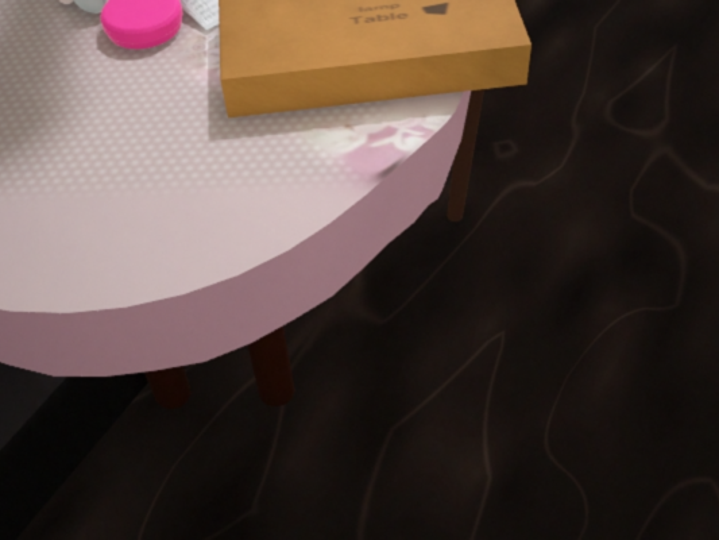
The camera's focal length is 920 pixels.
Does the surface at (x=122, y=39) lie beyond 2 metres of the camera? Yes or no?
no

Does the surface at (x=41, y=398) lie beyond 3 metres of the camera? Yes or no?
no

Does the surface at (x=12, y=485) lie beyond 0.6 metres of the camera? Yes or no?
yes

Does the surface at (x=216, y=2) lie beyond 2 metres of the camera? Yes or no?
no

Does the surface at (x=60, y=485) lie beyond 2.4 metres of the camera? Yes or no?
no

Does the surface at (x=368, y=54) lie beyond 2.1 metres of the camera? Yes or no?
no

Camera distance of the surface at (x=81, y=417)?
1.58 metres from the camera.

